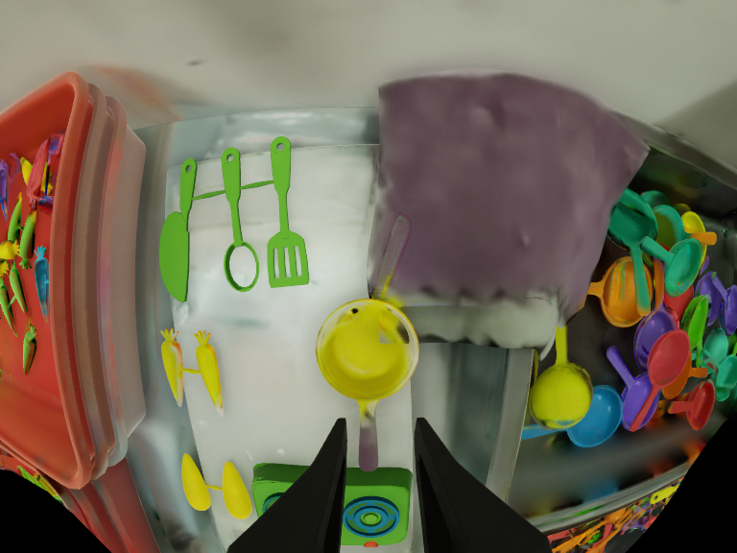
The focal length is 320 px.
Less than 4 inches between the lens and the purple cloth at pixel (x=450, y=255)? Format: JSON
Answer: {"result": false}
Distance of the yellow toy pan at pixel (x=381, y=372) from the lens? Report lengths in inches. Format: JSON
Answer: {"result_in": 6.0}
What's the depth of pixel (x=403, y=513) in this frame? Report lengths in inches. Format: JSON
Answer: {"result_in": 5.5}
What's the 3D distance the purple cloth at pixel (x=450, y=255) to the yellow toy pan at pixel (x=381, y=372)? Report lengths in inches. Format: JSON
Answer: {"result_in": 2.6}
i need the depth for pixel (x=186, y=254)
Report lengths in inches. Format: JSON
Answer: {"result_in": 6.0}
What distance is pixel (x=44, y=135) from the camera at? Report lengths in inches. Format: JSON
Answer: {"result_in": 4.5}
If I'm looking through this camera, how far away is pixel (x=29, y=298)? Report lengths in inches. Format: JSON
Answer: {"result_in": 5.1}
